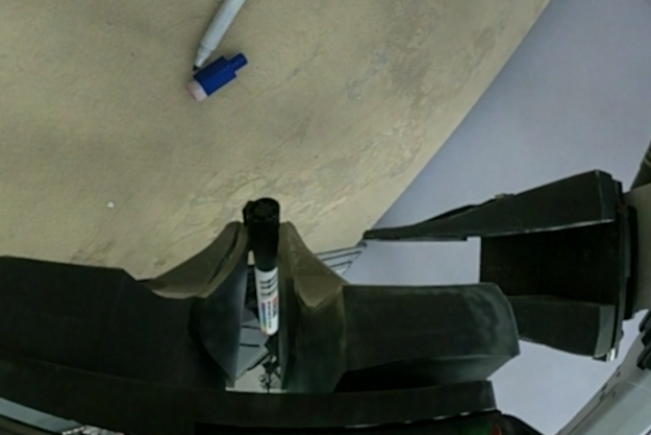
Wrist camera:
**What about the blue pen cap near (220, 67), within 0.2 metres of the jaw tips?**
yes

